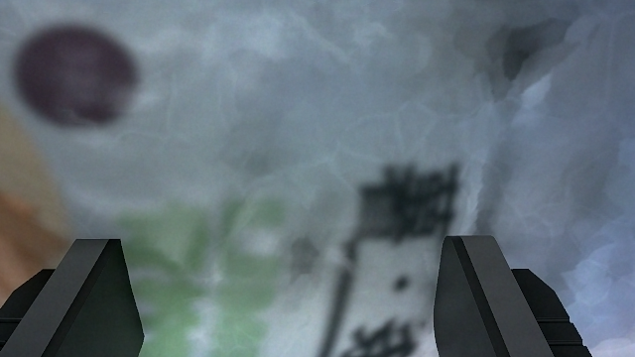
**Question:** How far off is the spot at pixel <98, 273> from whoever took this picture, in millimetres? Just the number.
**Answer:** 76

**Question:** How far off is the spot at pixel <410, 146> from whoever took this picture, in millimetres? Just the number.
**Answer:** 83

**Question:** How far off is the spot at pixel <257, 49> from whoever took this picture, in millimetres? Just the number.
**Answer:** 78

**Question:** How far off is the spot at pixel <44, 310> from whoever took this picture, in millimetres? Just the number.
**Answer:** 70

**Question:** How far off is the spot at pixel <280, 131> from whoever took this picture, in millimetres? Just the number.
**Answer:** 80

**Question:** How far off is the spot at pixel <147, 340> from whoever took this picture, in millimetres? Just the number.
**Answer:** 95

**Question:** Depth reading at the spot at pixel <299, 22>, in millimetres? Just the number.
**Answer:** 78

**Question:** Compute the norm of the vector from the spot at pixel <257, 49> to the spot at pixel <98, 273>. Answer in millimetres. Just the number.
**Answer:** 38

